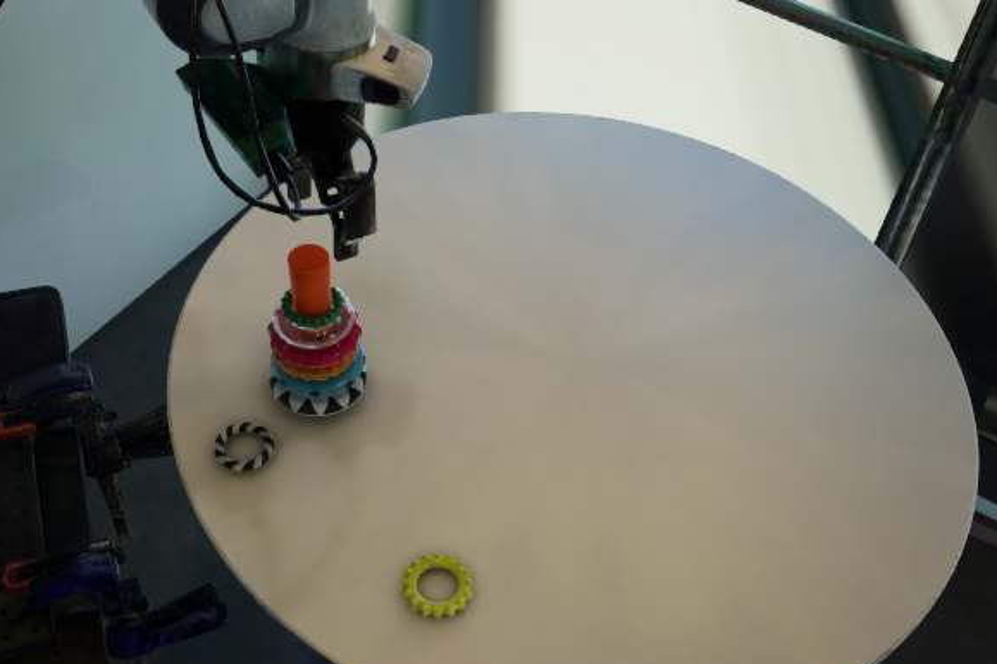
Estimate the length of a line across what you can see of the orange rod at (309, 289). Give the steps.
Actual size ≈ 7.8 cm
Edges: (308, 244), (311, 319)
Size in pixels = √((311 - 308)² + (319 - 244)²) = 75 px
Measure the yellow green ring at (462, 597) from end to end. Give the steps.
Actual size ≈ 6.7 cm
Edges: (404, 576), (471, 593)
Size in pixels = √((471 - 404)² + (593 - 576)²) = 69 px
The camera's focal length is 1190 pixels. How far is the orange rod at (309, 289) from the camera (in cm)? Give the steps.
Distance = focal length × actual size / size in pixels = 1190 × 7.8 / 75 = 123.8 cm
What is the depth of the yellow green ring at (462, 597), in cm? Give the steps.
Distance = focal length × actual size / size in pixels = 1190 × 6.7 / 69 = 115.6 cm
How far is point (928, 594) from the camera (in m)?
1.204
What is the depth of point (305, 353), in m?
1.204
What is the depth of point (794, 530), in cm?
123.9
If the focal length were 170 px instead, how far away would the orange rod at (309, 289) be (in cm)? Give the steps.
Distance = focal length × actual size / size in pixels = 170 × 7.8 / 75 = 17.7 cm
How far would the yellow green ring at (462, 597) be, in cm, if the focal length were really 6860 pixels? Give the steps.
Distance = focal length × actual size / size in pixels = 6860 × 6.7 / 69 = 666.1 cm
